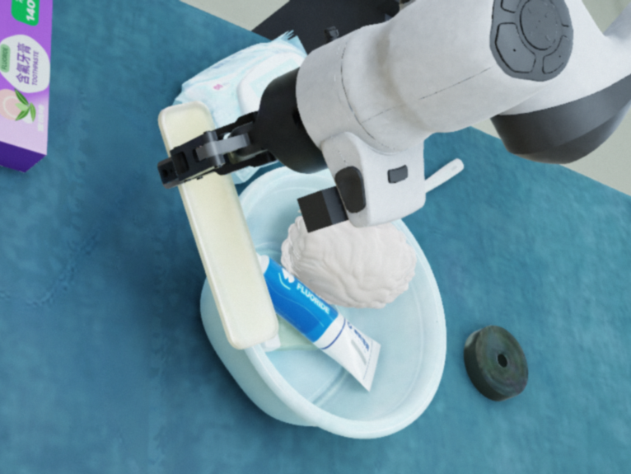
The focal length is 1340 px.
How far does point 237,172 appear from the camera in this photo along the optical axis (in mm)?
1254

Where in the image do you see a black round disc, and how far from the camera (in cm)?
[491, 369], 140.5 cm

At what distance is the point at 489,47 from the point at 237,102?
1.619ft

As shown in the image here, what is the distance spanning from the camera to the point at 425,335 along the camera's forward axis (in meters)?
1.26

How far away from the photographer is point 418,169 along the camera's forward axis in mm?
940

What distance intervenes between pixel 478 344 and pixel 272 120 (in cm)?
54.4

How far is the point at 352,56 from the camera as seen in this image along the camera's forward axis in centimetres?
87.9

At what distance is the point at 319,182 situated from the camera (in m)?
1.24

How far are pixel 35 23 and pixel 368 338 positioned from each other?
42.4 cm

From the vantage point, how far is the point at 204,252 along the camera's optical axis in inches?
40.79

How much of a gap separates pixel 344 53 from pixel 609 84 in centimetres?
18.6

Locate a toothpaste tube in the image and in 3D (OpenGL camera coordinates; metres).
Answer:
(337, 335), at (0.020, -0.090, -1.228)

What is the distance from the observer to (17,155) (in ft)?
3.64

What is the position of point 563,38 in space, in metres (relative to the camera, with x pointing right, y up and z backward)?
(0.154, 0.123, -0.831)

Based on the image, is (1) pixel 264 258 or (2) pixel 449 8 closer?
(2) pixel 449 8

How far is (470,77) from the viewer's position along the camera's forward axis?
0.82 meters

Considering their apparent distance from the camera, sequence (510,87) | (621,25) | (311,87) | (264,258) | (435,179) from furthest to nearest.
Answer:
(435,179) → (264,258) → (621,25) → (311,87) → (510,87)

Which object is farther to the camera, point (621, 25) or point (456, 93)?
point (621, 25)

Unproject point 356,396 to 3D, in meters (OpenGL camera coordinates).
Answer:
(0.038, -0.150, -1.257)
